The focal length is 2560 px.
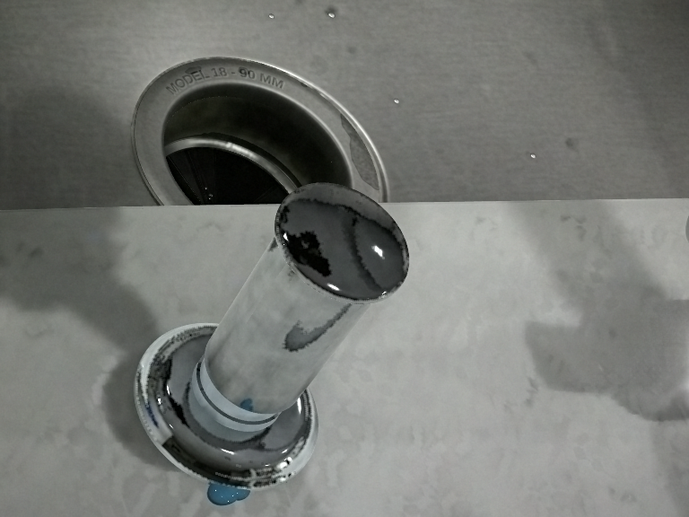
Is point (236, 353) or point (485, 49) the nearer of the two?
point (236, 353)

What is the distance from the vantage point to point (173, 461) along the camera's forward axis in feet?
2.28

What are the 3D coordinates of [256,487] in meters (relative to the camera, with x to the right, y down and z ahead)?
(-0.024, 0.063, 0.700)

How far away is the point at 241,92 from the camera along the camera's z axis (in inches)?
45.75

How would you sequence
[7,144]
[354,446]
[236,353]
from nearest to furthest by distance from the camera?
1. [236,353]
2. [354,446]
3. [7,144]

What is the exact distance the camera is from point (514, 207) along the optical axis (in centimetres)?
80.9

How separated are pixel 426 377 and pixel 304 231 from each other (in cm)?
11.3

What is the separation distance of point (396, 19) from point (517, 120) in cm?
7.5

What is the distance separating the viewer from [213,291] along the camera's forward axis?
738 mm

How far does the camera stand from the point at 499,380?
0.76 meters

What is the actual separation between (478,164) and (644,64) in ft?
0.43

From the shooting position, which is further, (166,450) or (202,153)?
(202,153)

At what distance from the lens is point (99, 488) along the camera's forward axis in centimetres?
68.1

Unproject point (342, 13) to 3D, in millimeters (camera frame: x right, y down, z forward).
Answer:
(-1, -115, 1205)

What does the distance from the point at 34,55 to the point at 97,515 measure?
0.47 metres

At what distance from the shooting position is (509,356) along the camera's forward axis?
770 millimetres

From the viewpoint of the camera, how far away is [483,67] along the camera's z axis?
1.22 m
